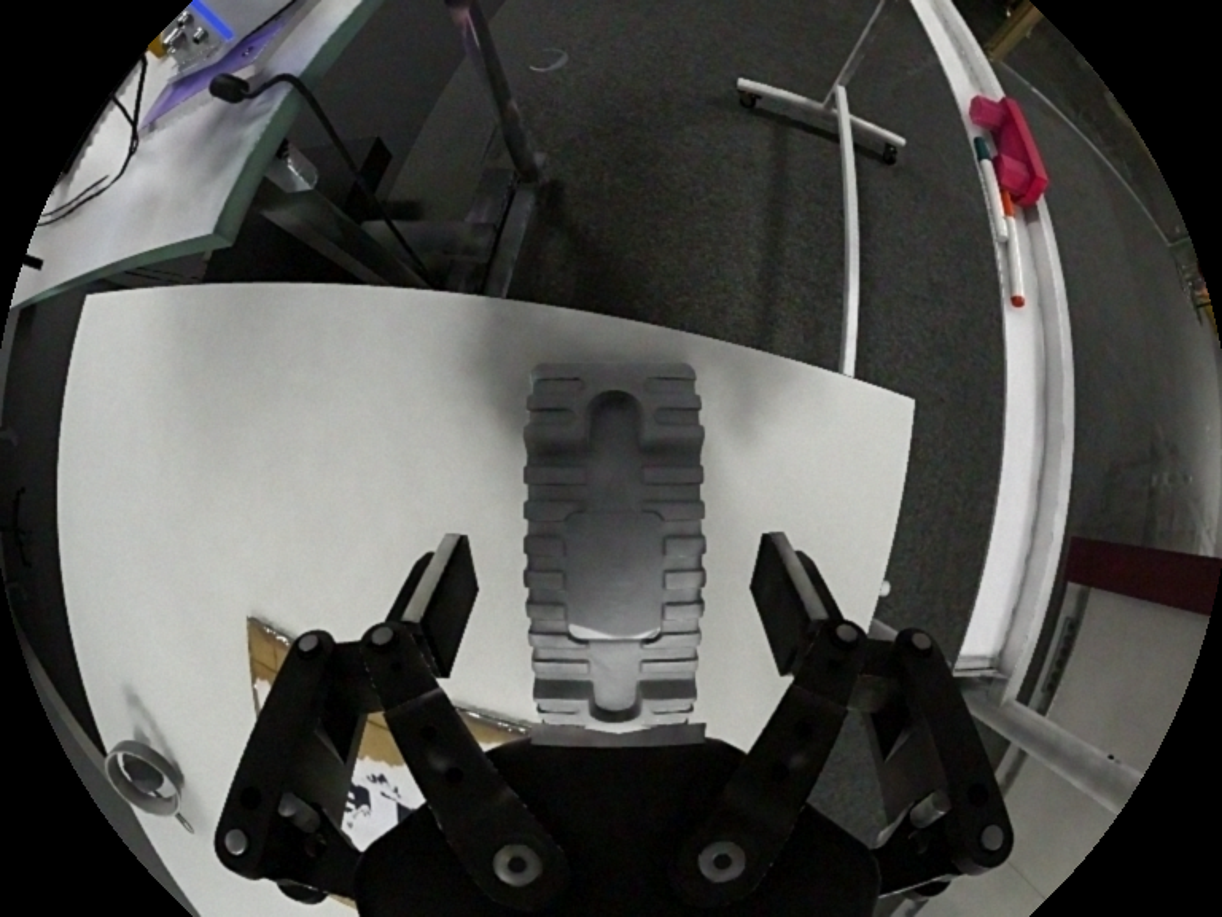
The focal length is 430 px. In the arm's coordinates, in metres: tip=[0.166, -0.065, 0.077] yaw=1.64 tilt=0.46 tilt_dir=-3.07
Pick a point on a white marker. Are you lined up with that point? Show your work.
White marker: pixel (1015, 287)
Spot straight below the gripper: (613, 522)
Offset right in the image ≈ 0.357 m
Offset up in the image ≈ 0.177 m
Image right, in the arm's axes = (cos(yaw), sin(yaw)) = (cos(1.64), sin(1.64)) = (-0.069, 0.998)
Image up, in the arm's axes = (-sin(yaw), cos(yaw)) = (-0.998, -0.069)
Move = offset right * image right + offset up * image up = 0.357 * (-0.069, 0.998) + 0.177 * (-0.998, -0.069) = (-0.201, 0.344) m
Goal = tip + move = (0.166, -0.065) + (-0.201, 0.344) = (-0.035, 0.279) m
Length of the move = sqrt((-0.201)^2 + 0.344^2) = 0.398 m
Lined up (within 0.02 m)? 0.398 >= 0.02, so no
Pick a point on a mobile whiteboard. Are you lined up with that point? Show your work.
Mobile whiteboard: pixel (1035, 550)
Spot straight below the gripper: (613, 522)
Offset right in the image ≈ 0.364 m
Offset up in the image ≈ -0.053 m
Image right, in the arm's axes = (cos(yaw), sin(yaw)) = (cos(1.64), sin(1.64)) = (-0.069, 0.998)
Image up, in the arm's axes = (-sin(yaw), cos(yaw)) = (-0.998, -0.069)
Move = offset right * image right + offset up * image up = 0.364 * (-0.069, 0.998) + (-0.053) * (-0.998, -0.069) = (0.028, 0.367) m
Goal = tip + move = (0.166, -0.065) + (0.028, 0.367) = (0.194, 0.302) m
Length of the move = sqrt(0.028^2 + 0.367^2) = 0.368 m
Lined up (within 0.02 m)? 0.368 >= 0.02, so no
